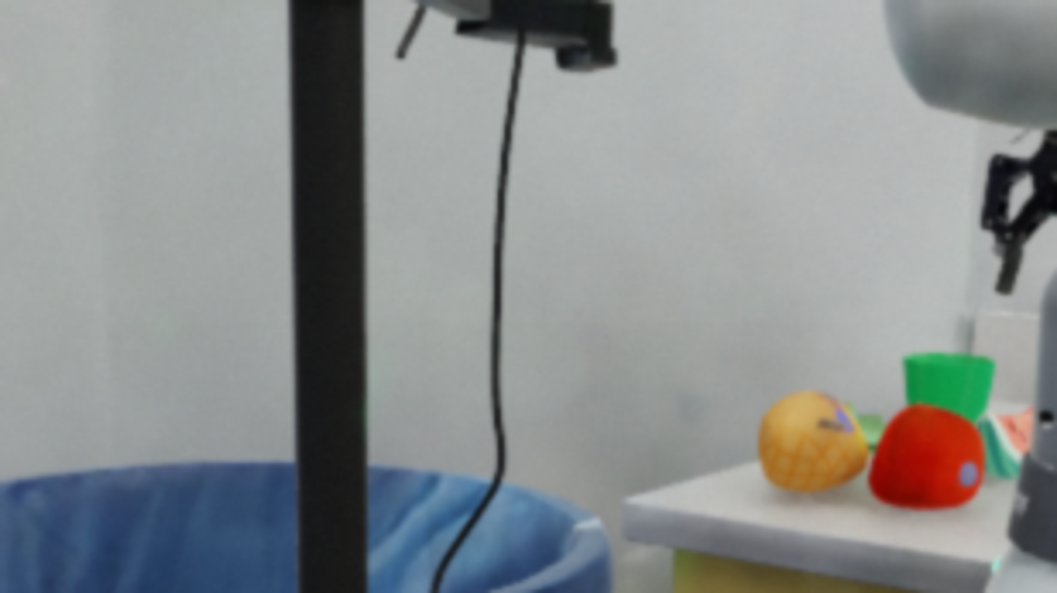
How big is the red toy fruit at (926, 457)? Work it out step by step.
True size ≈ 8.0 cm
Endpoints: (872, 457), (984, 457)
Size in the image = 984 - 872 = 112 px
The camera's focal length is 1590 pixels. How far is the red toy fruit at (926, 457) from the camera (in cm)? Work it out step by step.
Distance from the camera = focal length × true size / size in the image = 1590 × 8.0 / 112 = 113.6 cm
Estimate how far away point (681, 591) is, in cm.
116.3
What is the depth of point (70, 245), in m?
1.450
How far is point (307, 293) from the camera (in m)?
0.645
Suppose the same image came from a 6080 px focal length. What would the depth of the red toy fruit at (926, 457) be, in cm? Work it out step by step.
Distance from the camera = focal length × true size / size in the image = 6080 × 8.0 / 112 = 434.3 cm
